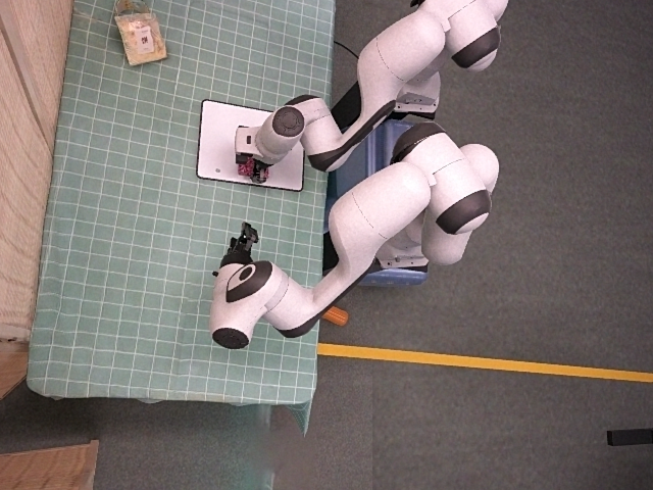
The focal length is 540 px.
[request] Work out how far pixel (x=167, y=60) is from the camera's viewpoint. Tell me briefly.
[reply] Roughly 4.8 ft.
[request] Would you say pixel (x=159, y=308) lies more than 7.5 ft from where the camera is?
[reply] no
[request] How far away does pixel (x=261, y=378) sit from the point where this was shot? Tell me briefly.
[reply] It's about 4.6 ft away.
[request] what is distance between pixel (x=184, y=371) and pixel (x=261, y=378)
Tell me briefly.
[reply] Close to 0.7 ft.
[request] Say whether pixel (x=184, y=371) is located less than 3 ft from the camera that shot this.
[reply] no
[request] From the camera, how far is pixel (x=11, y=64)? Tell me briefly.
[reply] I'd estimate 2.9 ft.
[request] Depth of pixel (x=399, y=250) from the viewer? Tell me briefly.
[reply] I'd say 4.9 ft.
